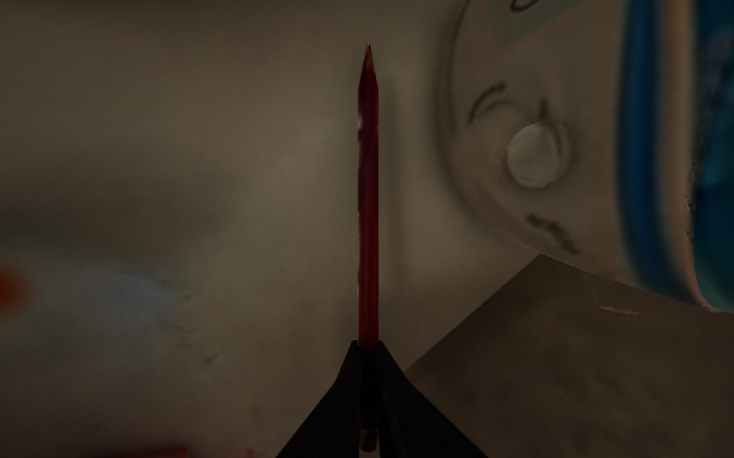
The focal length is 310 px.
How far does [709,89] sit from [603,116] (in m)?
0.023

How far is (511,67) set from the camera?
4.78 inches

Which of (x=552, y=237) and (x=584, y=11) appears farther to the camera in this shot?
(x=552, y=237)

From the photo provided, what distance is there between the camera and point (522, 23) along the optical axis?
115 mm

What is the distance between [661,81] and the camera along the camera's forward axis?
0.085 m

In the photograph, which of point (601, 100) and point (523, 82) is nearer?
point (601, 100)

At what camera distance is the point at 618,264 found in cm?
13.2

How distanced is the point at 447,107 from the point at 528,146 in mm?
62

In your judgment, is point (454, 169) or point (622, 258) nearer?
point (622, 258)

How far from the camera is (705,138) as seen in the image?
0.083 metres

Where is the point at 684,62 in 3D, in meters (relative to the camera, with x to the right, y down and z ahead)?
(0.079, -0.042, 0.080)

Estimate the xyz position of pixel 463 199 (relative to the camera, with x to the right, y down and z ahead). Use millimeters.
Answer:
(60, -19, 197)

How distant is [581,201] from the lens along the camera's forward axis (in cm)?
12.0

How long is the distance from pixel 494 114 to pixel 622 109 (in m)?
0.047

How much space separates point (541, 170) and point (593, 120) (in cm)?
2.1

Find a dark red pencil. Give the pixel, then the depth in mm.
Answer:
(369, 158), 118 mm

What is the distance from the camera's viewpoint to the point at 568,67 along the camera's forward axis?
0.336 ft

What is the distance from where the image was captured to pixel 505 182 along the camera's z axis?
146 millimetres
